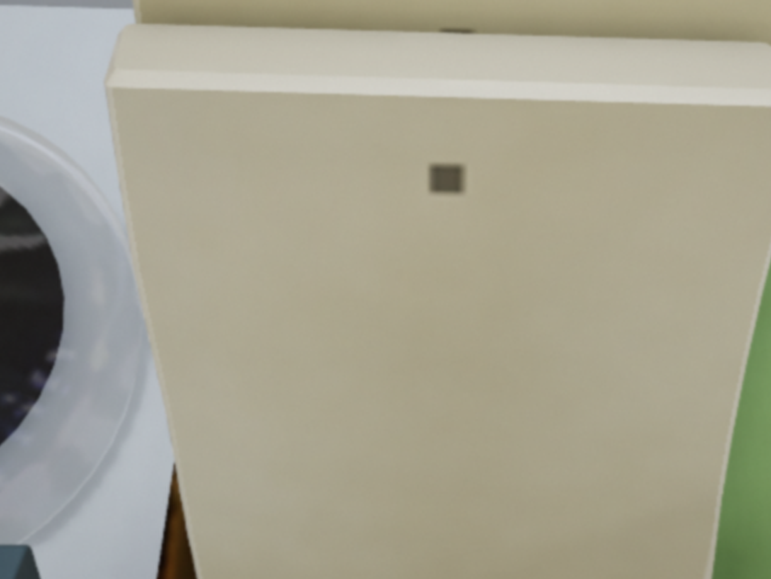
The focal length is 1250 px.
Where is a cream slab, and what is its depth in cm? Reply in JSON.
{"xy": [565, 283], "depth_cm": 9.9}
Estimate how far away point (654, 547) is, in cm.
11.8
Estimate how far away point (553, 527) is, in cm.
11.7
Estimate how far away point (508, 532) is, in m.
0.117
